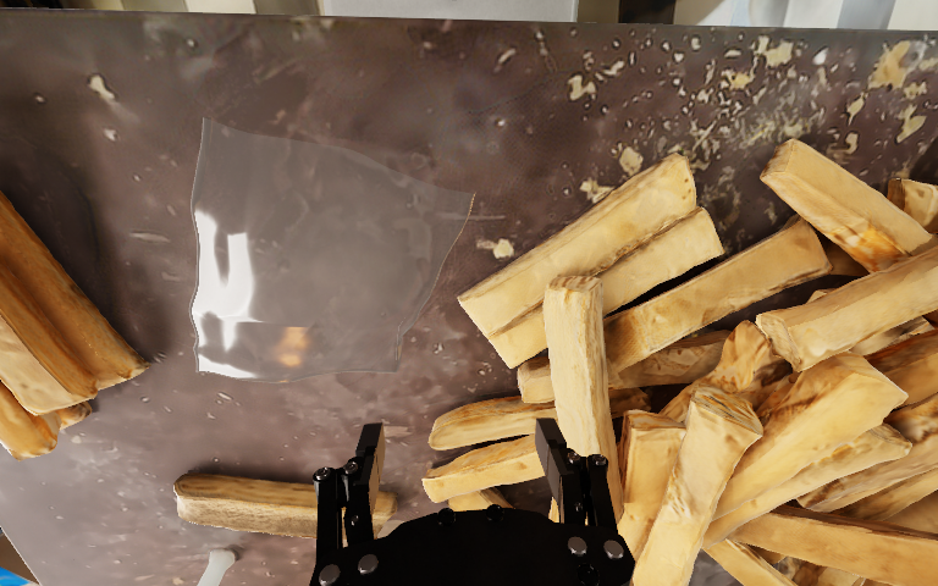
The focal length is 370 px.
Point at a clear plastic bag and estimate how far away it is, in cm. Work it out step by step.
Position in the image: (329, 236)
Opposite edges: (196, 242), (434, 287)
Apparent size = sqrt((434 - 196)^2 + (287 - 242)^2) = 242 px
Actual size: about 14.5 cm
Depth = focal length * actual size / apparent size = 370 * 14.5 / 242 = 22.2 cm
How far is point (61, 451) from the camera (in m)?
0.312
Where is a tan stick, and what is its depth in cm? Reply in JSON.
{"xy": [243, 514], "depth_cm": 32.3}
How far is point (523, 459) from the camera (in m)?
0.299
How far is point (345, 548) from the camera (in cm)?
10.9
